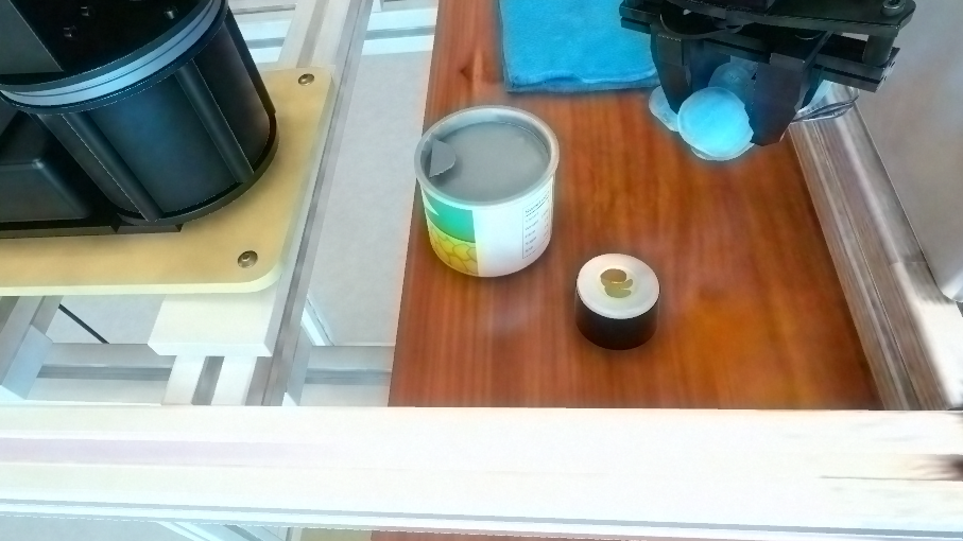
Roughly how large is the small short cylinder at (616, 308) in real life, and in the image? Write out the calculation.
Physical span ≈ 4.3 cm
Endpoints: (614, 349), (619, 253)
Span in pixels = √((619 - 614)² + (349 - 253)²) = 96 px
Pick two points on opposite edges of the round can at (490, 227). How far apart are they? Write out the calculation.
Physical span ≈ 6.0 cm
Endpoints: (429, 234), (552, 221)
Span in pixels = √((552 - 429)² + (234 - 221)²) = 124 px
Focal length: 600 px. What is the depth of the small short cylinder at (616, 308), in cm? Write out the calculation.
Depth = focal length × physical span / span in pixels = 600 × 4.3 / 96 = 26.9 cm
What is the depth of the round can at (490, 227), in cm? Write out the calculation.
Depth = focal length × physical span / span in pixels = 600 × 6.0 / 124 = 29.0 cm
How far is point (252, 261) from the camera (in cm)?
25.0
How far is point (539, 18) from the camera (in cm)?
40.1
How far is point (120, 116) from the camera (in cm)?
22.1
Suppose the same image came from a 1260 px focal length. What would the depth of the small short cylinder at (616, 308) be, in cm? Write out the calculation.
Depth = focal length × physical span / span in pixels = 1260 × 4.3 / 96 = 56.4 cm
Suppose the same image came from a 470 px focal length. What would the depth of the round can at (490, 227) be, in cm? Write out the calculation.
Depth = focal length × physical span / span in pixels = 470 × 6.0 / 124 = 22.7 cm
